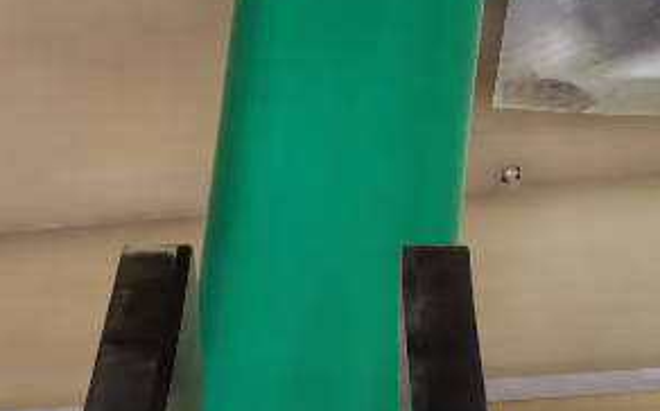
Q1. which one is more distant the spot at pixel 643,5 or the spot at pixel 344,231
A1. The spot at pixel 643,5.

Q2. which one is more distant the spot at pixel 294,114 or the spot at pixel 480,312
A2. The spot at pixel 480,312.

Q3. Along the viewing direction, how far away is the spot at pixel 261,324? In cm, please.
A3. ~25.2 cm.

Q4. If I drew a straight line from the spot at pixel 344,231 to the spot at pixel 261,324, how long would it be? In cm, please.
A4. ~2.1 cm.

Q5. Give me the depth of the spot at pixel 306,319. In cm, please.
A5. ~25.1 cm.

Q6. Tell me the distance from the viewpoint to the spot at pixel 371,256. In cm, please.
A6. ~25.3 cm.

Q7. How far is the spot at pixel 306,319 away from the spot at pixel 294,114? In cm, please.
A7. ~3.6 cm.

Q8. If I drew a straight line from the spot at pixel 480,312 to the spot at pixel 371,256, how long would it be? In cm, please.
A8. ~13.8 cm.

